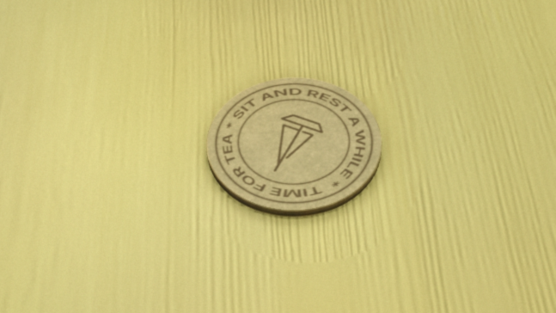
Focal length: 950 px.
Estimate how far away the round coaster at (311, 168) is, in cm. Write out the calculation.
Actual size ≈ 9.7 cm
Opposite edges: (206, 147), (381, 147)
Size in the image = 381 − 206 = 175 px
Distance from the camera = focal length × actual size / size in the image = 950 × 9.7 / 175 = 52.7 cm
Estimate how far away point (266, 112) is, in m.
0.55
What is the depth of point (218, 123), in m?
0.54
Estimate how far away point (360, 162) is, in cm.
51.8
